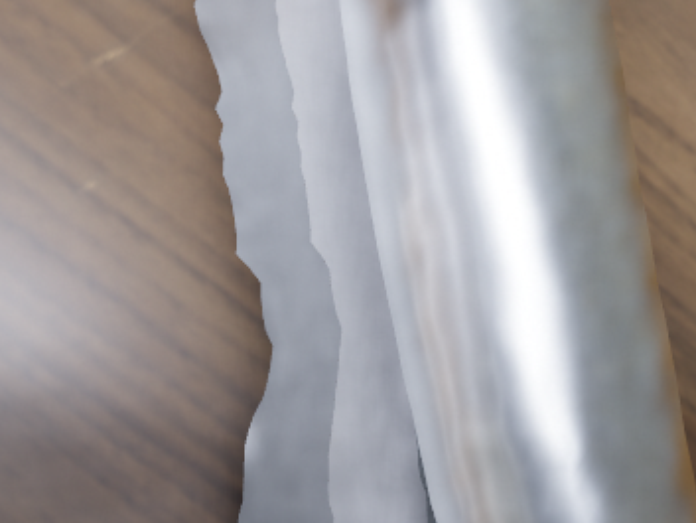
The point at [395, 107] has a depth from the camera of 0.172 metres.
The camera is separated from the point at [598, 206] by 0.168 metres.
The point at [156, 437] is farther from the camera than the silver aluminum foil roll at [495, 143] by 0.035 metres.
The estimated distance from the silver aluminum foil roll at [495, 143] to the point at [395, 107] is 0.020 metres.
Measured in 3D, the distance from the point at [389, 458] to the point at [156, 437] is 0.048 metres.
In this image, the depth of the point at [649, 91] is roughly 0.227 metres.
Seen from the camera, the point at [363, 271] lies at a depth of 0.205 metres.
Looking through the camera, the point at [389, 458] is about 0.204 metres away.
